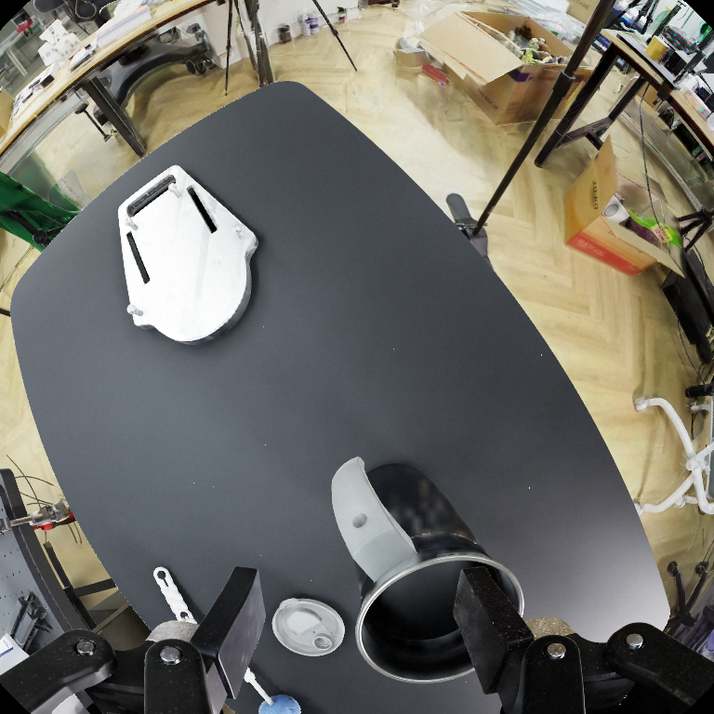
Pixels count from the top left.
Please estimate how far the flask lid at pixel column 310, row 626 lies from the white plate at pixel column 166, row 233. 524 mm
What's the depth of the flask lid at pixel column 310, row 626 in this frame? 303 mm
What is the distance between the camera and the white plate at pixel column 166, row 233? 370 mm
Guess how far pixel column 118, row 473 is from the lens. 345 mm
From the camera, how far is pixel column 628, row 545? 326 mm
